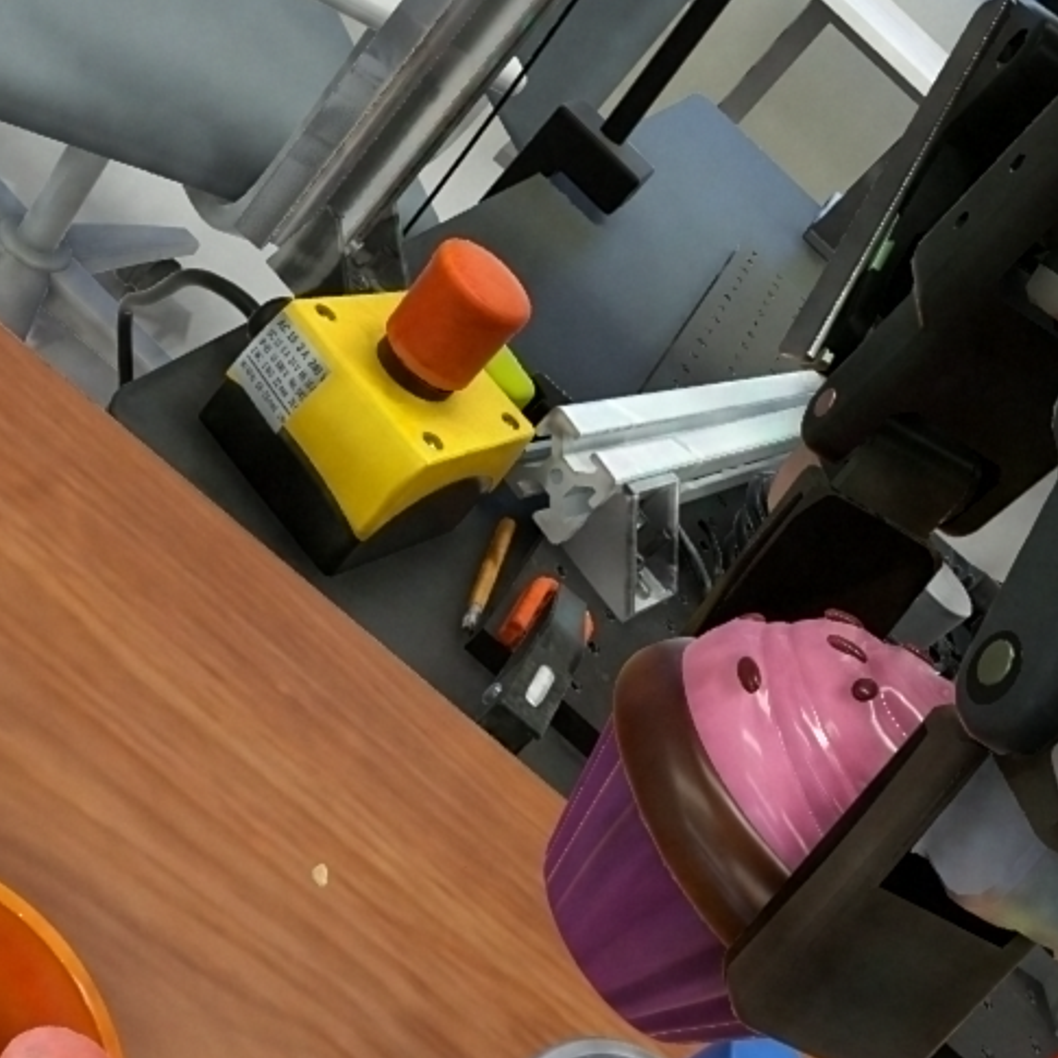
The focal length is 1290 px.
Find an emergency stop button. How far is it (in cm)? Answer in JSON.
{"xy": [347, 413], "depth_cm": 40.8}
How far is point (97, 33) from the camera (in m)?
1.027
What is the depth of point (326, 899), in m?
0.281
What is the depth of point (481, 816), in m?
0.329
